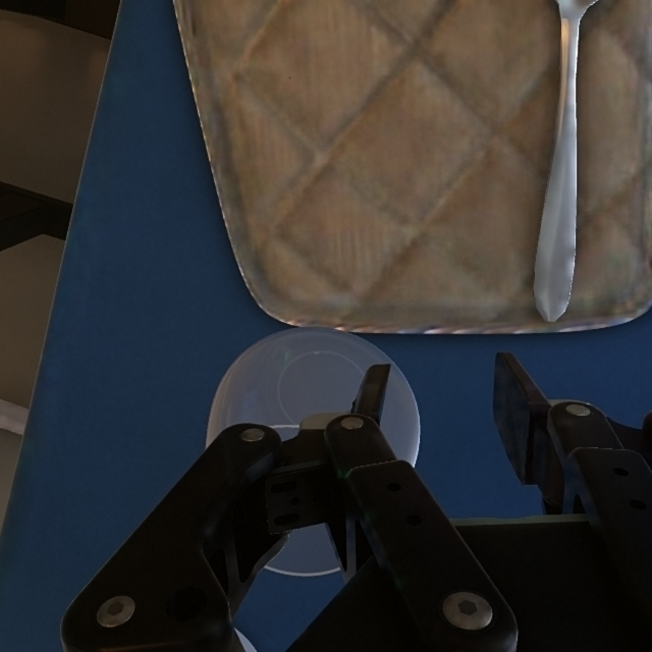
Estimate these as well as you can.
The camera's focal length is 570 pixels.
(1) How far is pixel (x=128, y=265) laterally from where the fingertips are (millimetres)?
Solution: 136 millimeters left, roughly.
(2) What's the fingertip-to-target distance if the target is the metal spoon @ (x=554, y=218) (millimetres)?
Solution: Close to 124 millimeters.
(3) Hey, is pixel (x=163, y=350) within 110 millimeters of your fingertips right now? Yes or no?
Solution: No.
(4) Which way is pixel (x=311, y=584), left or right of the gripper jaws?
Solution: For pixel (x=311, y=584), it's left.
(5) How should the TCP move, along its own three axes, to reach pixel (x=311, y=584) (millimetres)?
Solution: Move 41 millimeters left, 202 millimeters down and 134 millimeters forward.
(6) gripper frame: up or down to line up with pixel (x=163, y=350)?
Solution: For pointing at pixel (x=163, y=350), the required vertical shift in gripper coordinates is down.
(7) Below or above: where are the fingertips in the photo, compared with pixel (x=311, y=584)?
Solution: The fingertips appear above pixel (x=311, y=584) in the photo.
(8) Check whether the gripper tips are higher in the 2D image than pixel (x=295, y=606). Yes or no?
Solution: Yes.
